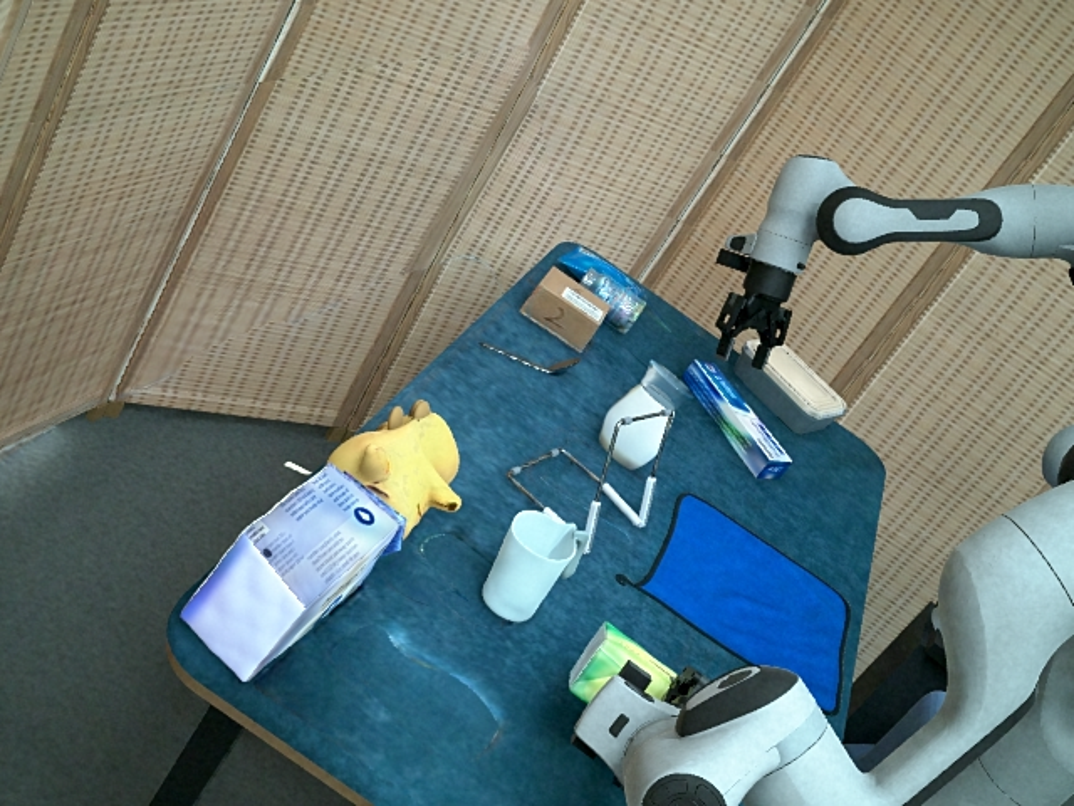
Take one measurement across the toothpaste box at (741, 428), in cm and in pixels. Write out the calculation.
Actual size ≈ 23.9 cm
Edges: (690, 364), (780, 477)
Apparent size = sqrt((780 - 690)^2 + (477 - 364)^2) = 144 px
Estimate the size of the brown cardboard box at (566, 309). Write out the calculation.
Actual size ≈ 11.1 cm
Edges: (535, 288), (595, 329)
Apparent size = sqrt((595 - 535)^2 + (329 - 288)^2) = 73 px
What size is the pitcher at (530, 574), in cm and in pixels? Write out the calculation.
Actual size ≈ 12.4 cm
Edges: (510, 621), (555, 519)
Apparent size = sqrt((555 - 510)^2 + (621 - 519)^2) = 111 px
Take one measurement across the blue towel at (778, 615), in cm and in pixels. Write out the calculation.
Actual size ≈ 29.1 cm
Edges: (663, 542), (843, 656)
Apparent size = sqrt((843 - 663)^2 + (656 - 542)^2) = 213 px
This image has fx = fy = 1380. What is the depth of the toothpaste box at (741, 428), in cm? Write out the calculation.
Distance from the camera = focal length * actual size / apparent size = 1380 * 23.9 / 144 = 229.0 cm
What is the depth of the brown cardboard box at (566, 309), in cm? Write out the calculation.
Distance from the camera = focal length * actual size / apparent size = 1380 * 11.1 / 73 = 209.8 cm
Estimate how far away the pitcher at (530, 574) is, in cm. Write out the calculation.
Distance from the camera = focal length * actual size / apparent size = 1380 * 12.4 / 111 = 154.2 cm
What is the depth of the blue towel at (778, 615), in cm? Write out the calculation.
Distance from the camera = focal length * actual size / apparent size = 1380 * 29.1 / 213 = 188.5 cm
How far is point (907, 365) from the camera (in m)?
2.84
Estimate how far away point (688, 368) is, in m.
2.27
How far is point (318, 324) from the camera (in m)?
2.73
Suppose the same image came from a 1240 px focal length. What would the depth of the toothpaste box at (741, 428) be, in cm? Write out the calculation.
Distance from the camera = focal length * actual size / apparent size = 1240 * 23.9 / 144 = 205.8 cm
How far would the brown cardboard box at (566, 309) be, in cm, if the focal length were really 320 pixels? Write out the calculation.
Distance from the camera = focal length * actual size / apparent size = 320 * 11.1 / 73 = 48.7 cm
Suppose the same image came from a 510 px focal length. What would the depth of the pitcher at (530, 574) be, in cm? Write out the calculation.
Distance from the camera = focal length * actual size / apparent size = 510 * 12.4 / 111 = 57.0 cm
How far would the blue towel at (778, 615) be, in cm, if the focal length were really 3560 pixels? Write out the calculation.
Distance from the camera = focal length * actual size / apparent size = 3560 * 29.1 / 213 = 486.4 cm
